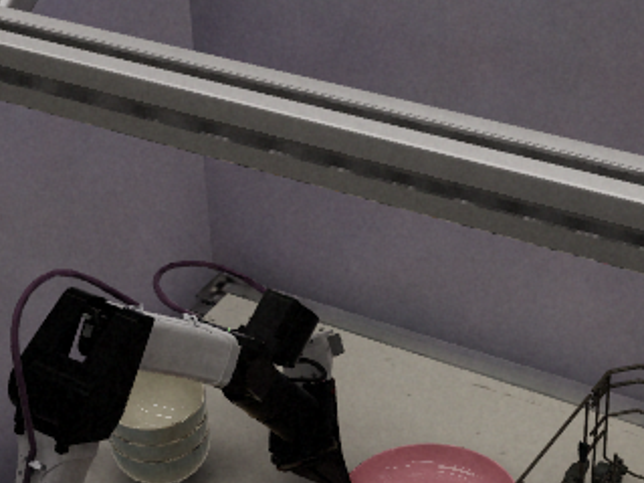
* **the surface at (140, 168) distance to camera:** 7 ft
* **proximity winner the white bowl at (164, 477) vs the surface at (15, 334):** The surface at (15, 334)
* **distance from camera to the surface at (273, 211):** 7 ft
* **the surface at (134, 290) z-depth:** 7 ft
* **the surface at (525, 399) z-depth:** 7 ft
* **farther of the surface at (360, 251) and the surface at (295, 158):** The surface at (360, 251)
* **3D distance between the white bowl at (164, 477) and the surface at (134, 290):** 1 ft
